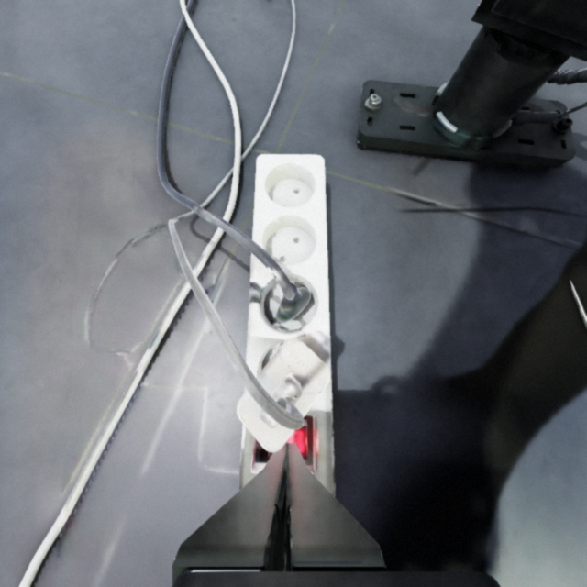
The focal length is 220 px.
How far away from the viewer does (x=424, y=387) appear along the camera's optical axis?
0.174 m

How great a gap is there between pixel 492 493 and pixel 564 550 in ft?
0.177

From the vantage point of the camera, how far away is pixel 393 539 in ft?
0.498

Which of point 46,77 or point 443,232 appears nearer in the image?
point 443,232

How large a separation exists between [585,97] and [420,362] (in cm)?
35.0

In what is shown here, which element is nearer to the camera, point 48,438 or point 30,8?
point 48,438

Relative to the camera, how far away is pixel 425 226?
0.673 ft

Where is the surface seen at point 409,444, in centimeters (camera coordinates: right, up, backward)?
(8.6, -11.2, -16.5)

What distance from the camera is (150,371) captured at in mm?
174

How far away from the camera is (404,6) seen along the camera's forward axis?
0.271 meters

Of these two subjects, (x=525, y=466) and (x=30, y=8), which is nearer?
(x=525, y=466)

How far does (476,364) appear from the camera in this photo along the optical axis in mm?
178

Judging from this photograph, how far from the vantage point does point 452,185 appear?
0.215 meters

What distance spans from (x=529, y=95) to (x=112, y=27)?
0.429 metres

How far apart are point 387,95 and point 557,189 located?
7.40 inches

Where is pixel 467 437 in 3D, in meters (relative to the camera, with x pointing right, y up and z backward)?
(0.130, -0.108, -0.166)

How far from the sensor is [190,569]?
49 mm

